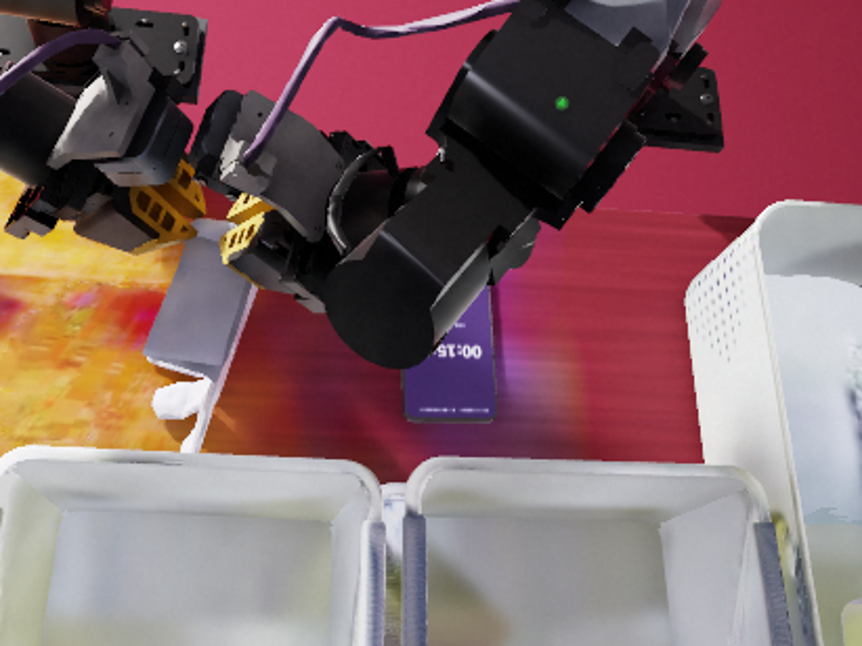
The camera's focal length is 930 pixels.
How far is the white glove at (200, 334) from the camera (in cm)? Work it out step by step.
Actual size ≈ 5.1 cm
Edge pixels: (155, 318), (235, 348)
Size in the image = √((235 − 155)² + (348 − 318)²) = 85 px
Depth = focal length × actual size / size in the image = 930 × 5.1 / 85 = 55.8 cm
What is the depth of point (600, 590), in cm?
67.1
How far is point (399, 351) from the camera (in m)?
0.411
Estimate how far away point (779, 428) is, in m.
0.611
